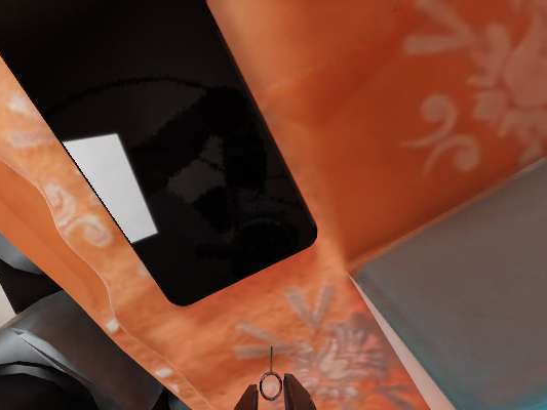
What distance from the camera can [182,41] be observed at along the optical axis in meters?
0.071

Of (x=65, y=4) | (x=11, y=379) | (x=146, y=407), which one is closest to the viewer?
(x=65, y=4)

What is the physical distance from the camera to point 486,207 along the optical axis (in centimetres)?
9.0

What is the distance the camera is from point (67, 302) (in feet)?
0.514

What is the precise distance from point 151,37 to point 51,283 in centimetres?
23.5

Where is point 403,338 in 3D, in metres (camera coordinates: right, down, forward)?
(0.036, 0.038, 0.063)

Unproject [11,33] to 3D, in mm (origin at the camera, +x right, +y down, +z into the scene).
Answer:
(-89, -58, 66)

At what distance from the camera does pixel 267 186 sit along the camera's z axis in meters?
0.083

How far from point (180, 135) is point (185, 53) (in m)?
0.027

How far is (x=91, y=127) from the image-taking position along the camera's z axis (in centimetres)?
7.4

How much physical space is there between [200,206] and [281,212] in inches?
1.27

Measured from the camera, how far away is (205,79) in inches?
2.92

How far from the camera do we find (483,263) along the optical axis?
71mm

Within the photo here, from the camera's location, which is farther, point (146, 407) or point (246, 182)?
point (146, 407)

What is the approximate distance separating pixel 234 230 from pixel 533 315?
0.274 feet

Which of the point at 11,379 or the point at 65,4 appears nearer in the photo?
the point at 65,4

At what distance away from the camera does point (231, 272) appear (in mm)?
90
